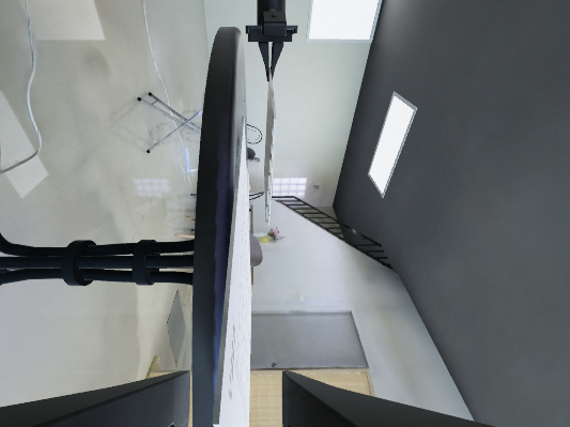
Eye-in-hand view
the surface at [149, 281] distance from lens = 47.3 centimeters
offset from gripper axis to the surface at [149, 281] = Left: 18.2 centimeters; down: 3.9 centimeters
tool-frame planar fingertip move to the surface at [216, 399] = Left: 0.7 centimeters; down: 0.5 centimeters
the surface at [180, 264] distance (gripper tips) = 39.7 centimeters
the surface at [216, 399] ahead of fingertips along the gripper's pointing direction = 0.6 centimeters
